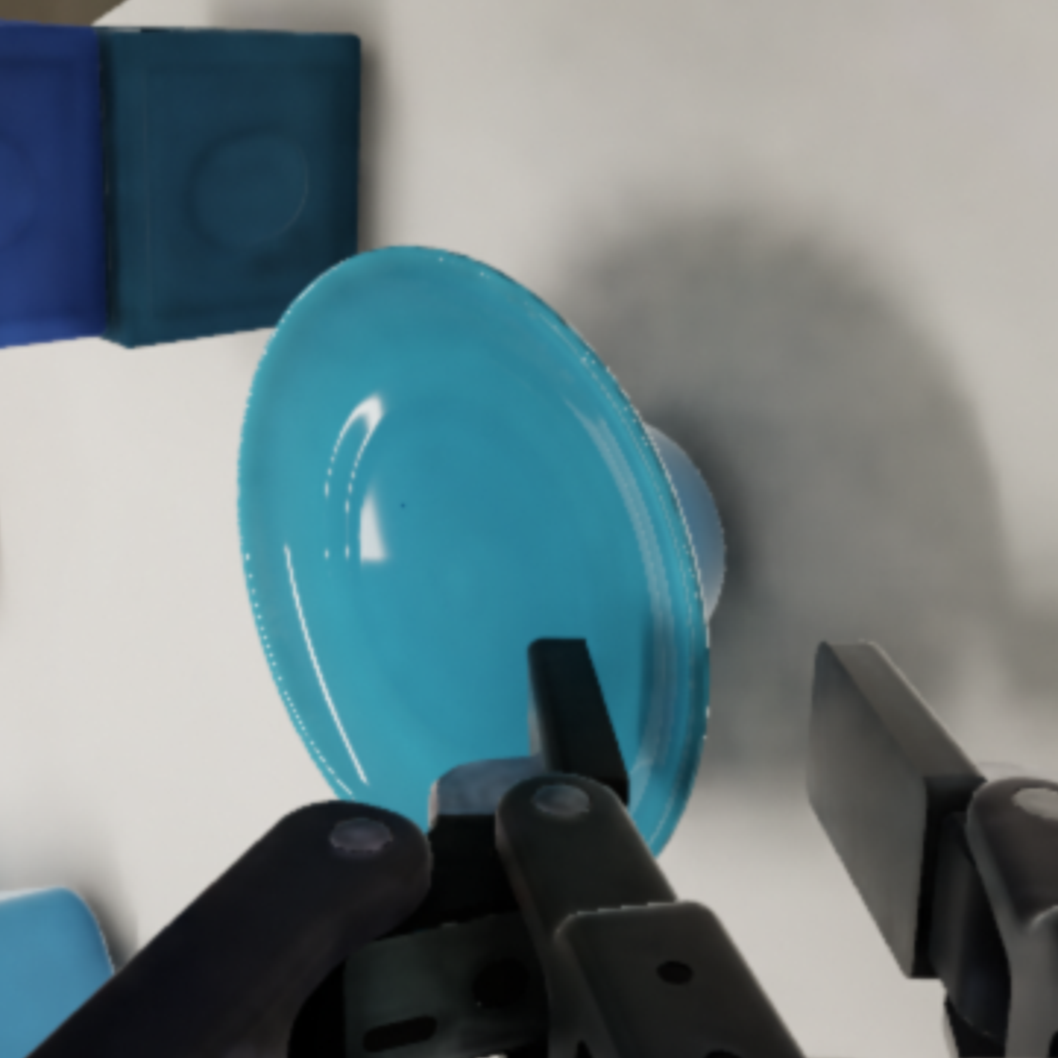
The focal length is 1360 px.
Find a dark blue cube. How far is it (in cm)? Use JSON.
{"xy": [227, 183], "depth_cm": 24.7}
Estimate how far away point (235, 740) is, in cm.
34.6
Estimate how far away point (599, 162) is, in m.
0.220
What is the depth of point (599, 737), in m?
0.138
